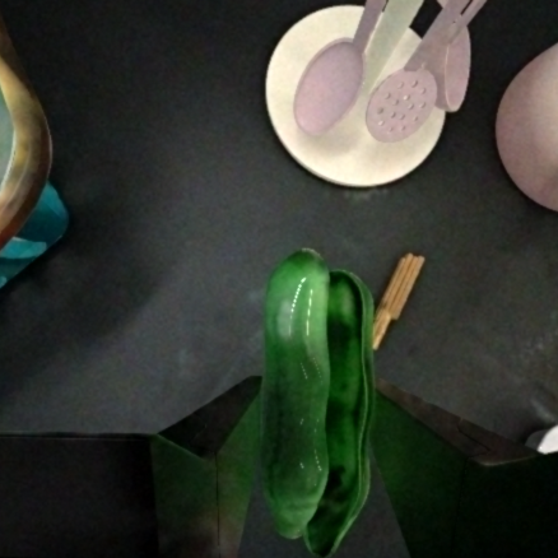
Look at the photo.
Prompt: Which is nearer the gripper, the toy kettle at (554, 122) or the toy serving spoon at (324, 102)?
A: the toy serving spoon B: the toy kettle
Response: A

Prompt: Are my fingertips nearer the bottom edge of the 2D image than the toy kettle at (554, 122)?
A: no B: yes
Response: B

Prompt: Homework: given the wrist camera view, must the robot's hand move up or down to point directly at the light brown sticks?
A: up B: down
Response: A

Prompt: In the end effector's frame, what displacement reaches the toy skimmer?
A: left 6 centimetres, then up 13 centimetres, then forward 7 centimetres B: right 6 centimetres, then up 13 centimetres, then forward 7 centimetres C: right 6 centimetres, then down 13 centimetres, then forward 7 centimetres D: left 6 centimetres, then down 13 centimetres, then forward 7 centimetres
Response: B

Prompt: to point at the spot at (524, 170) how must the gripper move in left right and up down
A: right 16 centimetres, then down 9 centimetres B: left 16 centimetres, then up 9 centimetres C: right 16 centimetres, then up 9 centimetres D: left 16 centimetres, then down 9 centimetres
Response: C

